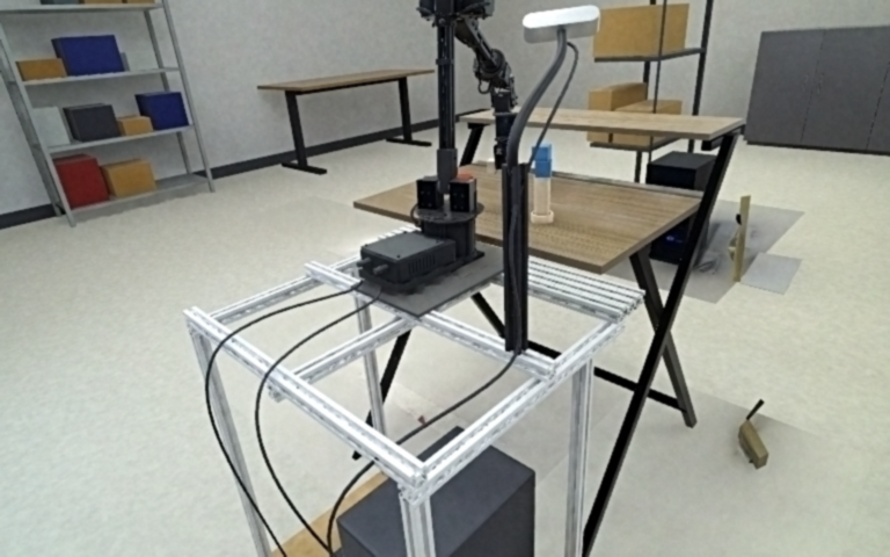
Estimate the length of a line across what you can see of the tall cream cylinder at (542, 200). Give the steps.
Physical span ≈ 7.2 cm
Opposite edges: (542, 177), (542, 215)
Span in the image = 215 − 177 = 38 px
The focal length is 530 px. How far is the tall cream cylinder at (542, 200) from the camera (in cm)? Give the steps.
Distance from the camera = focal length × physical span / span in the image = 530 × 7.2 / 38 = 100.4 cm
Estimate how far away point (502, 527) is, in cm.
75.1
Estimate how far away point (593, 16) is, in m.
0.620
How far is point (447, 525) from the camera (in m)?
0.708
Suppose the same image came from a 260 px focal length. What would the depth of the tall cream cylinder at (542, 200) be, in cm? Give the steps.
Distance from the camera = focal length × physical span / span in the image = 260 × 7.2 / 38 = 49.3 cm
